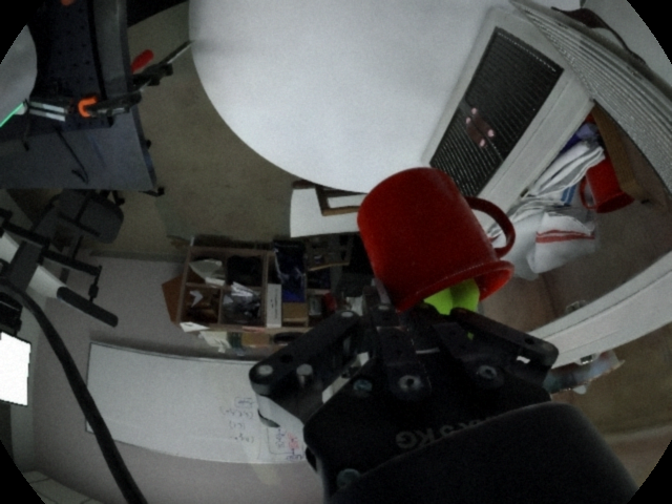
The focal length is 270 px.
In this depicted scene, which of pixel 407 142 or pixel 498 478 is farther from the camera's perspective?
pixel 407 142

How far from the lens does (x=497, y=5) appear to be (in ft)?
0.957

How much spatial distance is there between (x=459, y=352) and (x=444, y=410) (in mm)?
24

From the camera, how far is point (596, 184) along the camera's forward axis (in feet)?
0.814

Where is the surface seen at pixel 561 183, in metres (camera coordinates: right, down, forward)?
(0.347, -0.106, 0.296)

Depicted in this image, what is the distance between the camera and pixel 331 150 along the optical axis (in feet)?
2.141

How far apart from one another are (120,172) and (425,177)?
1.643ft

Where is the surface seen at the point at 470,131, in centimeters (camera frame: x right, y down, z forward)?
(25.9, -23.1, 42.8)

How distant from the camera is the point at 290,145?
24.69 inches

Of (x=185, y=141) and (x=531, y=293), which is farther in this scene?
(x=185, y=141)

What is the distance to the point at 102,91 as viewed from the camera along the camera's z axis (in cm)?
21.3

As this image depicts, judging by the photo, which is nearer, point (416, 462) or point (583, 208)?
point (416, 462)

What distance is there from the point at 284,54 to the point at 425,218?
488 millimetres

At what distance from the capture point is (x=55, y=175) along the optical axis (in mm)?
309

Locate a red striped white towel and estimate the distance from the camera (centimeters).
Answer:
[572,236], 34.4 centimeters

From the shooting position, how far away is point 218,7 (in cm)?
30.4

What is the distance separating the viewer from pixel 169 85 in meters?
0.986

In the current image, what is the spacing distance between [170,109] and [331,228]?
117.9 centimetres

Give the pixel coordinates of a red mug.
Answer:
(442, 242)
